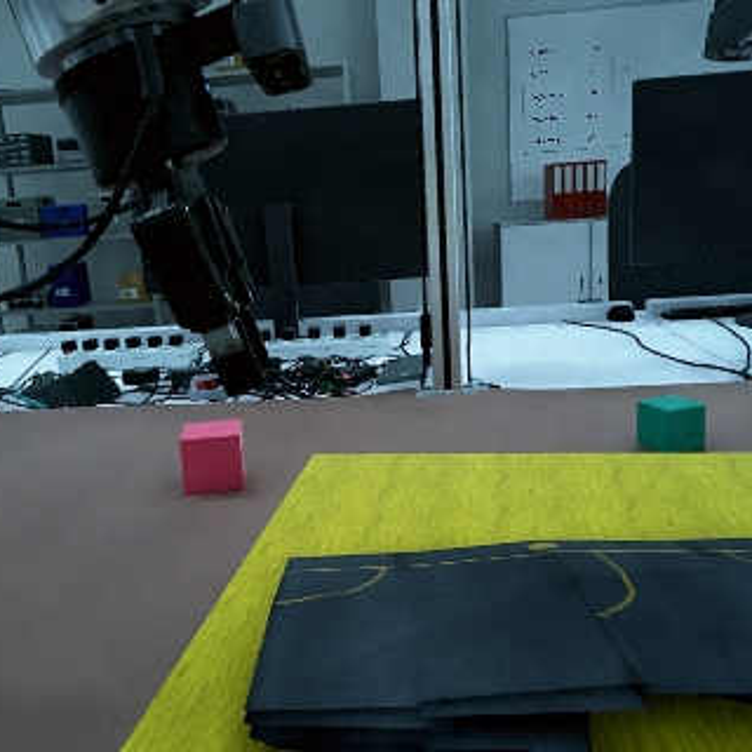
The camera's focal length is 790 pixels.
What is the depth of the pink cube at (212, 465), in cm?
85.6
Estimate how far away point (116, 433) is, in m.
1.08
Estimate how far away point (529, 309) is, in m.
1.73
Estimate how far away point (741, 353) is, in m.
1.31
